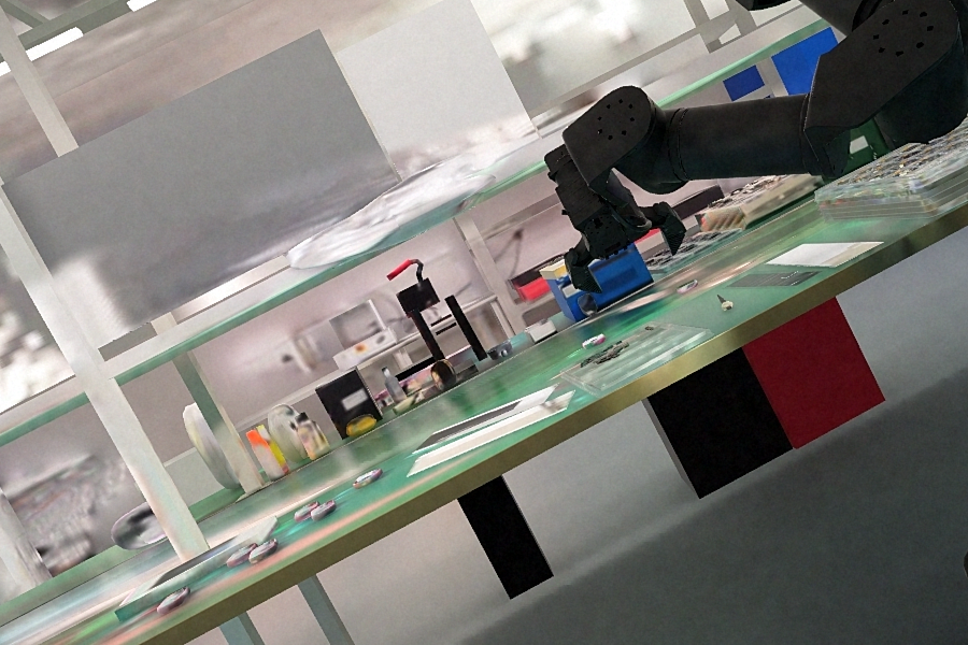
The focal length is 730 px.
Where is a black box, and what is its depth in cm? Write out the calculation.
Position in the image: (333, 393)
Edge pixels: (328, 414), (369, 391)
Apparent size = sqrt((369 - 328)^2 + (414 - 391)^2) = 47 px
Real size ≈ 11.9 cm
Depth = focal length * real size / apparent size = 730 * 11.9 / 47 = 184.8 cm
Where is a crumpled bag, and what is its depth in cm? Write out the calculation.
Position in the image: (429, 195)
Edge pixels: (291, 267), (468, 178)
Apparent size = sqrt((468 - 291)^2 + (267 - 178)^2) = 198 px
Real size ≈ 35.0 cm
Depth = focal length * real size / apparent size = 730 * 35.0 / 198 = 129.0 cm
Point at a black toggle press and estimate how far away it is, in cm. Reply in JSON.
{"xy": [428, 296], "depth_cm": 185.5}
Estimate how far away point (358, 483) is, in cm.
124.4
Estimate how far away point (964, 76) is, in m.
0.613
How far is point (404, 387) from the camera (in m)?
2.064
